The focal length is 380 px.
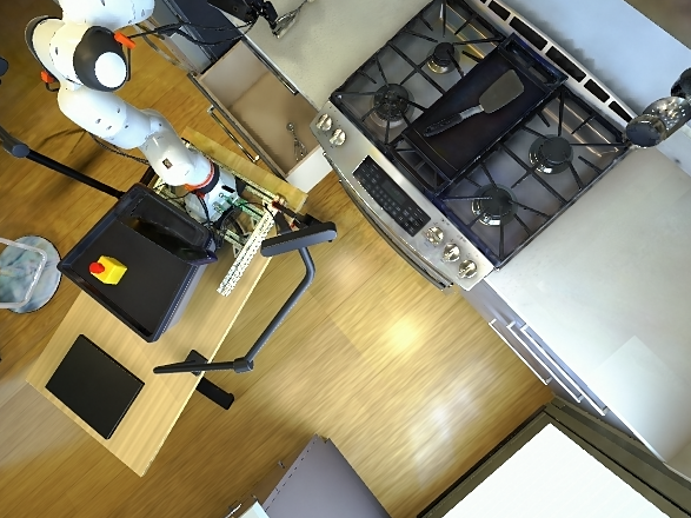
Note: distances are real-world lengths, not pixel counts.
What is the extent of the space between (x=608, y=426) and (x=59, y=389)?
204.8 centimetres

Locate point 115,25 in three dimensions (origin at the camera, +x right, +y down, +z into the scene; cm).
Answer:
(-48.8, -49.6, 81.1)

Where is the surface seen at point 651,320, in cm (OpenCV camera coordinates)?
(85.2, 17.2, 103.4)

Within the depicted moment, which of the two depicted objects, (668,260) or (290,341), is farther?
(290,341)

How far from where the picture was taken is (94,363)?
1.45m

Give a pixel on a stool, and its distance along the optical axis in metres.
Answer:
(41, 251), 2.256 metres

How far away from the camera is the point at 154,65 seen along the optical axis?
8.221ft

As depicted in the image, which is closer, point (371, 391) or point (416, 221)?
point (416, 221)

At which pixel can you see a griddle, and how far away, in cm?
(469,134), 112.3 cm

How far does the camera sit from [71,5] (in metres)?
0.75

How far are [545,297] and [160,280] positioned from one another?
1.23 m

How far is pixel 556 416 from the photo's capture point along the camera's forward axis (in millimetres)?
1686

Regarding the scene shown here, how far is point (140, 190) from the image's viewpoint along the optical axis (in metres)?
1.35

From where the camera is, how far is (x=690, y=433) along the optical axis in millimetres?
983

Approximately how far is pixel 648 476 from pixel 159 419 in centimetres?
158.0

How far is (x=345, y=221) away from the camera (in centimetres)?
215.2

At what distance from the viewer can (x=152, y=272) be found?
1.30 meters

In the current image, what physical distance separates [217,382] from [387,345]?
99.1 centimetres

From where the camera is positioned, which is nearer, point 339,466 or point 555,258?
point 555,258
